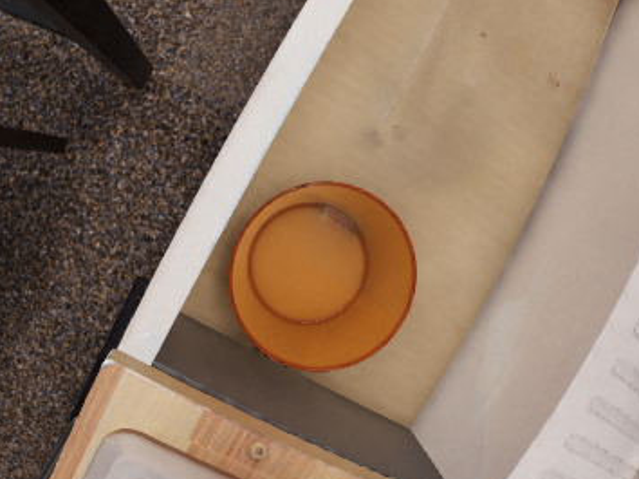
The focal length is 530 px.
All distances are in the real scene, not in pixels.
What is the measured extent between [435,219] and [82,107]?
1.785 feet

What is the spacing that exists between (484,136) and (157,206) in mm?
496

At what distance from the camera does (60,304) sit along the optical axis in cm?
65.7

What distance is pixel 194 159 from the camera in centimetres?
66.7

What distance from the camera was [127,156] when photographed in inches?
25.63

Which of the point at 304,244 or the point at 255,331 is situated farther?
the point at 304,244

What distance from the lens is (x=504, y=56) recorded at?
0.878ft

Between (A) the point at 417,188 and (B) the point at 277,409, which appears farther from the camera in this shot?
(A) the point at 417,188

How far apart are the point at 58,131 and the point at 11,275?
8.38 inches

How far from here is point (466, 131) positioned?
26.8 centimetres

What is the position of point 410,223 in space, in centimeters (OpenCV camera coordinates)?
(4.7, -0.9, 26.8)

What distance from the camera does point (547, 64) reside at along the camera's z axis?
27.5 cm

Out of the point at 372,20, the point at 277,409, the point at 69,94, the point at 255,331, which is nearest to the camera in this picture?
the point at 277,409

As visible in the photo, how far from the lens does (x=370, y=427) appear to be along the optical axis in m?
0.244

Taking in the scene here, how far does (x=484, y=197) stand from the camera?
0.901 ft

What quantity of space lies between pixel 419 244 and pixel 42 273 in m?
0.574

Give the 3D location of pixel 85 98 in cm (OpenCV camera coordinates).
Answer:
(-30.3, -19.3, 63.2)
